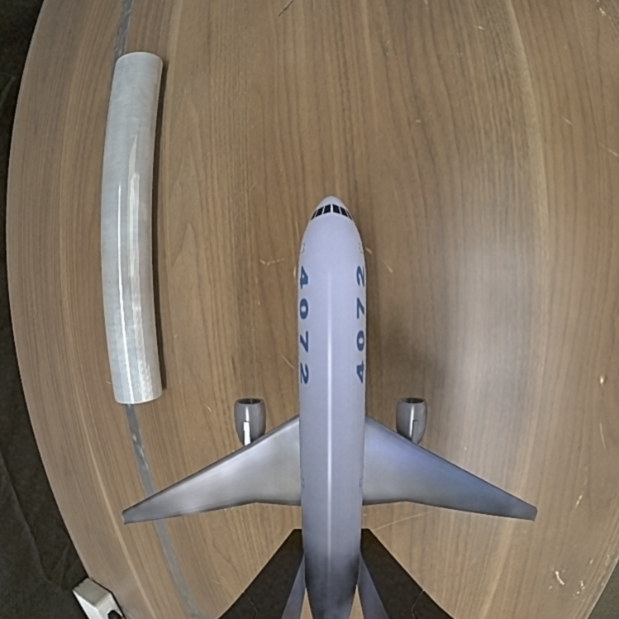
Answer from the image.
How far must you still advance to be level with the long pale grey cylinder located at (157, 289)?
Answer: about 0.21 meters
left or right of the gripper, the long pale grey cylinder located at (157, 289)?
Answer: left
